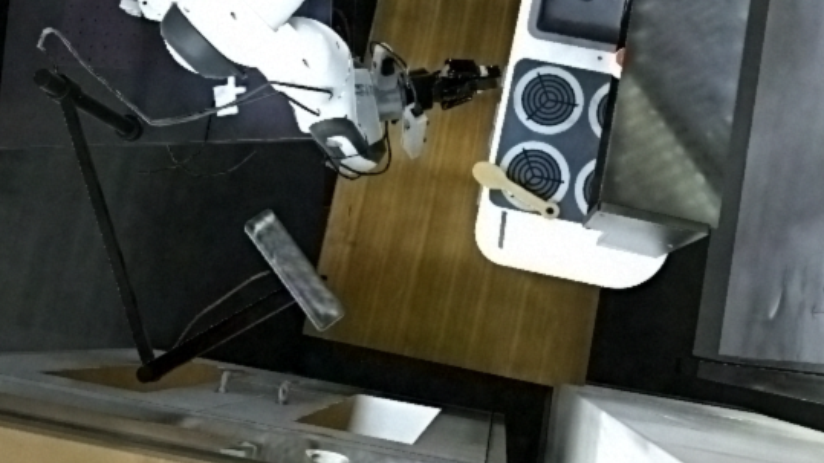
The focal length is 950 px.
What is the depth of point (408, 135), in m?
1.594
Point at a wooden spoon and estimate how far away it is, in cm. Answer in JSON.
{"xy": [493, 173], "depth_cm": 157.2}
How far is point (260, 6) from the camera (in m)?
1.121
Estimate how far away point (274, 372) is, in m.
2.353
